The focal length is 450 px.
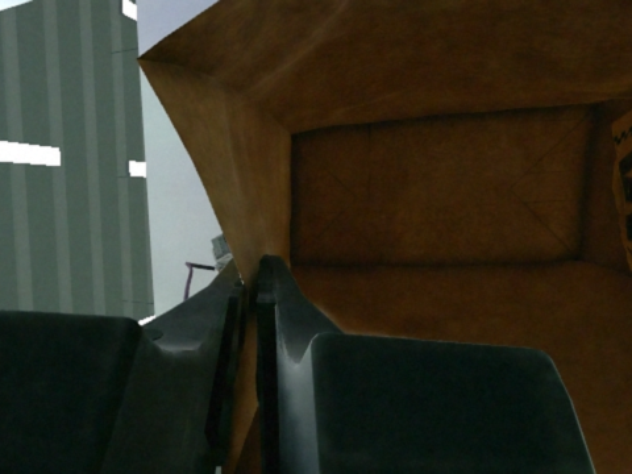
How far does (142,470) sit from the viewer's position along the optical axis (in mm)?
41

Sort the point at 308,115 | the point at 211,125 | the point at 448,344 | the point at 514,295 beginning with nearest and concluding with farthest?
1. the point at 448,344
2. the point at 211,125
3. the point at 308,115
4. the point at 514,295

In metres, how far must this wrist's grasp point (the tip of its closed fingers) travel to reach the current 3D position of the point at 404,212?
0.268

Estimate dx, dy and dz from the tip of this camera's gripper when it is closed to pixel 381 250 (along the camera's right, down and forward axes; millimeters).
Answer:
(74, 9, 258)

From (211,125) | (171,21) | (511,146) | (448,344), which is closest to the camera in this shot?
(448,344)

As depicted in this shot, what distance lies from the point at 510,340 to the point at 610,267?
0.114 metres

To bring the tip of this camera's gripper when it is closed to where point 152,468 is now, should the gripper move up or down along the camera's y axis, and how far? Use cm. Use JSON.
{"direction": "down", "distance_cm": 2.0}

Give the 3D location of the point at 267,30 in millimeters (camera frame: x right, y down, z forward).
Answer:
(-15, -63, 139)

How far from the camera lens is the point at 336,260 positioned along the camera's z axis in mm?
406

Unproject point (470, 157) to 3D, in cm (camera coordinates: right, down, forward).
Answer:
(12.8, -6.6, 38.1)

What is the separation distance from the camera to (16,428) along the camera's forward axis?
29 mm

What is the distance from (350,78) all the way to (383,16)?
0.077m

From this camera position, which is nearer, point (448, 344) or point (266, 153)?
point (448, 344)

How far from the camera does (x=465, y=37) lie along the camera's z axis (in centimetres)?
23.2

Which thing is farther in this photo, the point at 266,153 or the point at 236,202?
the point at 266,153

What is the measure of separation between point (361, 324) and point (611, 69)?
207 millimetres

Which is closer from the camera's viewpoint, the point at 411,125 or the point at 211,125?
the point at 211,125

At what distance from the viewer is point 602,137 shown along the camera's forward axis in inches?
14.07

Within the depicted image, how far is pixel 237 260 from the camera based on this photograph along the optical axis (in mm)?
109

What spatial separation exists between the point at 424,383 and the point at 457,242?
0.376m

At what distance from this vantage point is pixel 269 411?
8.8cm

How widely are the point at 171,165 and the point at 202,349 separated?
96.5cm

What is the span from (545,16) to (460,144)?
6.95 inches

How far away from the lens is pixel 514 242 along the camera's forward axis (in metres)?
0.390

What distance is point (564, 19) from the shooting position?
0.676ft

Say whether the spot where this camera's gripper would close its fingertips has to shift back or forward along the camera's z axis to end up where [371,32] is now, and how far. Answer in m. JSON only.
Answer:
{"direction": "forward", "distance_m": 0.063}

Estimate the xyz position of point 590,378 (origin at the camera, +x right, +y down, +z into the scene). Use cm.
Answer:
(14.2, 7.4, 24.2)
